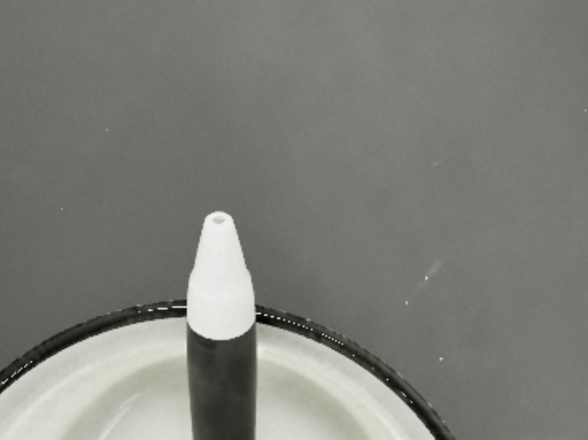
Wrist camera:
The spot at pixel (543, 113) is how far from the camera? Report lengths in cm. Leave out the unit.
27.7
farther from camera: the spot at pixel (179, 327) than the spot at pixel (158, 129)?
no
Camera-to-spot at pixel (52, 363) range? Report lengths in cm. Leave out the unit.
18.4
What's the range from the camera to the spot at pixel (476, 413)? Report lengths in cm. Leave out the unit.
26.9
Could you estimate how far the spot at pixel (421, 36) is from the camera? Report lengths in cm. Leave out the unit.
27.8
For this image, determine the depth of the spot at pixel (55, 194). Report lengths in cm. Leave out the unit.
27.2
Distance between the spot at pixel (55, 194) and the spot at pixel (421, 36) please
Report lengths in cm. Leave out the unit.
9.4
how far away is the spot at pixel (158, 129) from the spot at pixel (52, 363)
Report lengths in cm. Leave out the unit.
10.0
